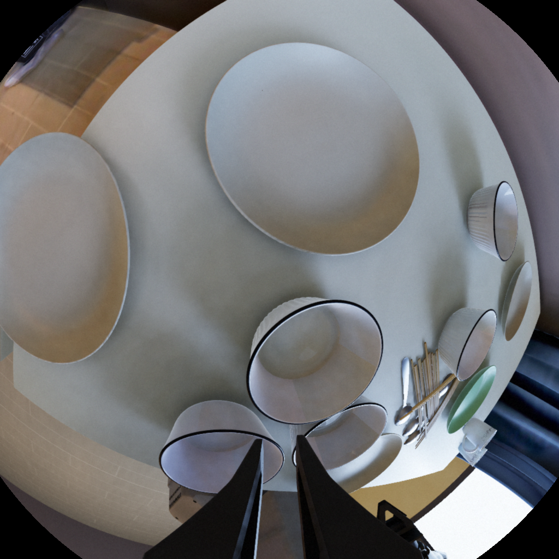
Find how much the cream plate seen at [309, 105] is above or below the end effector axis, per the wrist camera.
(A) 20.8 cm up (B) 20.8 cm down
A
Could you estimate how far the white bowl seen at [310, 349] is from the fingertips of the gripper?
(A) 26.7 cm (B) 13.2 cm
B
how far should the hand go to the side and up or down to be in front of the spot at [385, 449]
(A) 18.8 cm to the left; 26.8 cm down (B) 18.8 cm to the right; 26.8 cm up (C) 18.8 cm to the right; 26.8 cm down (D) 18.8 cm to the left; 26.8 cm up
C
Where does the spot at [221, 155] sit relative to the end effector, in its frame, along all three axes?
(A) 4.1 cm to the right; 14.8 cm up; 8.9 cm forward (B) 4.1 cm to the left; 14.8 cm down; 8.9 cm forward (C) 4.1 cm to the left; 14.8 cm up; 8.9 cm forward (D) 4.1 cm to the right; 14.8 cm down; 8.9 cm forward
C
Measure how far the metal spoon seen at [404, 409] is from the gripper's fingertips.
(A) 148.7 cm (B) 53.2 cm (C) 31.8 cm (D) 89.0 cm
C
How much approach distance remains between the fingertips and the cream plate seen at [309, 105]?
(A) 7.0 cm (B) 4.0 cm (C) 12.2 cm
C
how far ahead along the gripper direction is the spot at [203, 416]
(A) 41.4 cm (B) 12.6 cm (C) 6.9 cm (D) 22.8 cm
C
